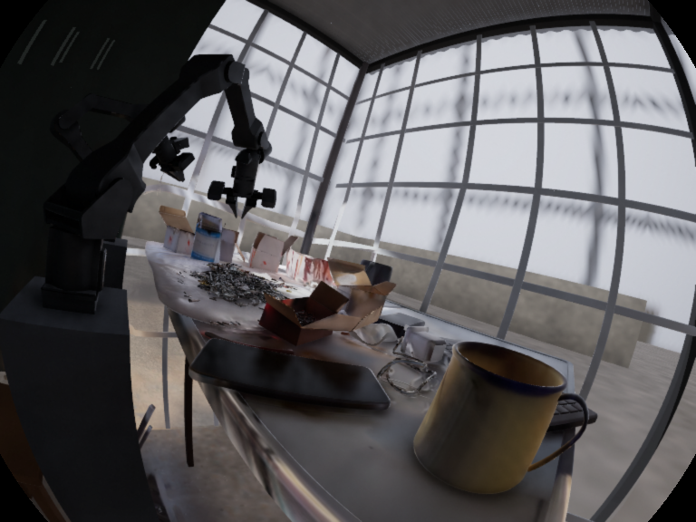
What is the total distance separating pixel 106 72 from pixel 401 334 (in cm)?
126.8

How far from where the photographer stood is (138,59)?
612mm

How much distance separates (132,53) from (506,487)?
1.37m

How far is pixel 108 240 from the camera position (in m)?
0.51

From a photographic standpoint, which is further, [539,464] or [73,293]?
[73,293]

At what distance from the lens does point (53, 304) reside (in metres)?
0.15

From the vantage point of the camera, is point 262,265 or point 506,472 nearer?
point 506,472

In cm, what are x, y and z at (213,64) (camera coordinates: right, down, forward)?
(-19.4, -28.2, 29.0)

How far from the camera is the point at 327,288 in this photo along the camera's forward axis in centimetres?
38.5

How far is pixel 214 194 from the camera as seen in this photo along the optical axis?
24.98 inches

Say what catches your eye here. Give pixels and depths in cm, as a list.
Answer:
- yellow enamel mug (493, 381): 11.9 cm
- red-black box (278, 322): 30.4 cm
- small white-blue box (205, 225): 67.0 cm
- black smartphone (241, 366): 19.8 cm
- cardboard box (265, 257): 78.3 cm
- white charger plug (417, 343): 34.6 cm

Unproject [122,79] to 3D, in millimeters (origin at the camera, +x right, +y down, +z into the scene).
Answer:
(-825, -666, 601)

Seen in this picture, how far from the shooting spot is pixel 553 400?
0.352 feet

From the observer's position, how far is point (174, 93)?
258 mm

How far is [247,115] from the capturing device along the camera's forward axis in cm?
48.6

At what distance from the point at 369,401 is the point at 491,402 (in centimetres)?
10.6

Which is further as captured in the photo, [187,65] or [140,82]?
[140,82]

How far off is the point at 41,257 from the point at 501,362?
49.11 inches
